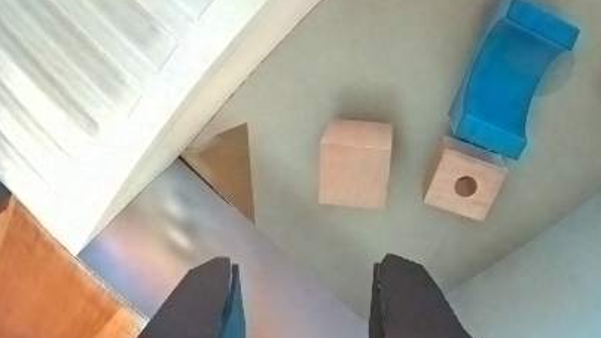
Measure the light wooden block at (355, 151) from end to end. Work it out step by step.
Real size ≈ 4.0 cm
Edges: (350, 206), (358, 120)
Size in the image = √((358 - 350)² + (206 - 120)²) = 86 px
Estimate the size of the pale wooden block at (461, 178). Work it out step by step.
Real size ≈ 3.4 cm
Edges: (428, 166), (498, 191)
Size in the image = √((498 - 428)² + (191 - 166)²) = 74 px
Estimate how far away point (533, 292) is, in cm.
17.9
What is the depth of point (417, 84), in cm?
17.8
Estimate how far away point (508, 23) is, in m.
0.14
